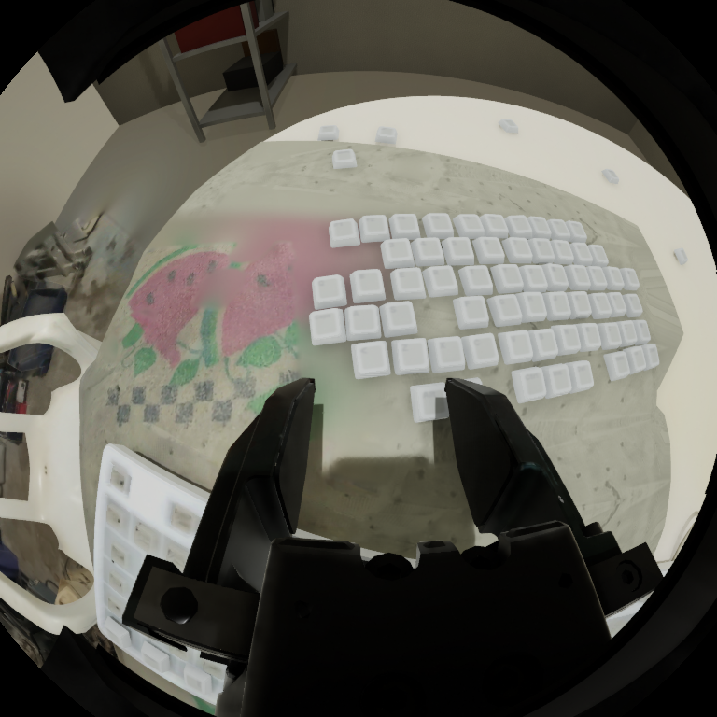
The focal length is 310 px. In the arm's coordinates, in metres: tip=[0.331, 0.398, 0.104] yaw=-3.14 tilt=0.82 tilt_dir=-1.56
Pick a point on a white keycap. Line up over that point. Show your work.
White keycap: pixel (333, 321)
Going straight down, the gripper lands at: (380, 396)
Gap right in the picture ≈ -0.022 m
Gap up in the picture ≈ 0.032 m
Picture right, in the arm's axes = (cos(yaw), sin(yaw)) = (cos(-3.14), sin(-3.14)) = (-1.000, -0.002)
Picture up, in the arm's axes = (-sin(yaw), cos(yaw)) = (0.002, -1.000)
Move = gap right × picture right + gap up × picture up = -0.022 × (-1.000, -0.002) + 0.032 × (0.002, -1.000) = (0.022, -0.032) m
Target = tip + move = (0.331, 0.398) + (0.022, -0.032) = (0.353, 0.366) m
Distance to move = √(0.022² + (-0.032)²) = 0.039 m
Already lined up (within 0.02 m)? 0.039 ≥ 0.02, so no
